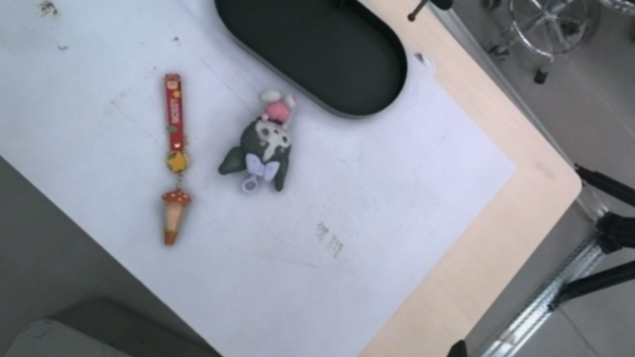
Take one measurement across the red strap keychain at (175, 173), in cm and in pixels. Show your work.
True span ≈ 20.4 cm
Endpoints: (170, 74), (178, 230)
Span in pixels = √((178 - 170)² + (230 - 74)²) = 156 px
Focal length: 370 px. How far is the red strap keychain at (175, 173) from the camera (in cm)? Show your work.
Depth = focal length · true span / span in pixels = 370 · 20.4 / 156 = 48.4 cm
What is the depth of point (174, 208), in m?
0.46
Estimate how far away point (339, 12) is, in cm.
55.2
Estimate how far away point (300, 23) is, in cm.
53.8
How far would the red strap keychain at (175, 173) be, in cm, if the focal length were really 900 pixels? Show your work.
Depth = focal length · true span / span in pixels = 900 · 20.4 / 156 = 117.7 cm
